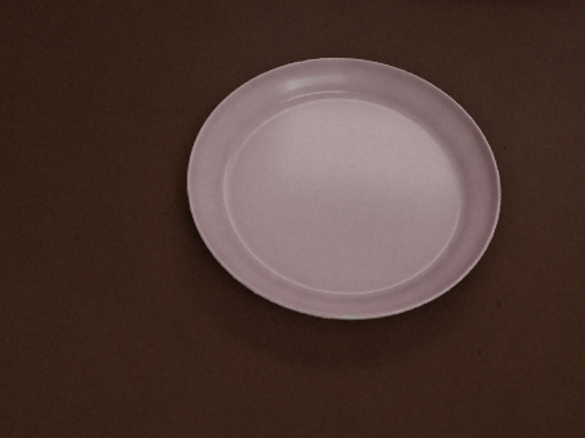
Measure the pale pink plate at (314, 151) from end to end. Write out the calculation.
True size ≈ 19.0 cm
Opposite edges: (186, 188), (500, 188)
Apparent size = 500 - 186 = 314 px
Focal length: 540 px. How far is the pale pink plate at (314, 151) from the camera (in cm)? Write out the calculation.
Depth = focal length * true size / apparent size = 540 * 19.0 / 314 = 32.7 cm
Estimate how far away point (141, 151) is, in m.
0.353
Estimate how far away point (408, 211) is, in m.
0.336
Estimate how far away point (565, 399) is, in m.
0.281
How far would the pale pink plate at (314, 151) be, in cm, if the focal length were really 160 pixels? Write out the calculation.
Depth = focal length * true size / apparent size = 160 * 19.0 / 314 = 9.7 cm
